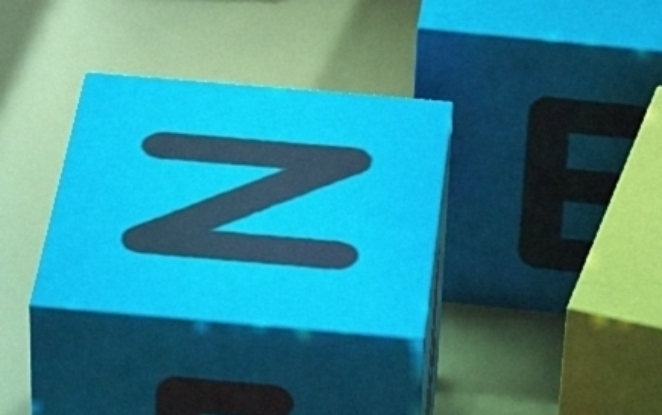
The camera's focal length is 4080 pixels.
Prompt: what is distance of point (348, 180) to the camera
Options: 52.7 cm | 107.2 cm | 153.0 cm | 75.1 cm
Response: 52.7 cm

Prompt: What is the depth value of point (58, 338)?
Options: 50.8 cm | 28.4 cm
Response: 50.8 cm

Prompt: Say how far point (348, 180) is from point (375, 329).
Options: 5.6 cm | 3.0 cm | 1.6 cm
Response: 3.0 cm

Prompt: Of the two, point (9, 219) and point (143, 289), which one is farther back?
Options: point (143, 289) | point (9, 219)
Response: point (9, 219)

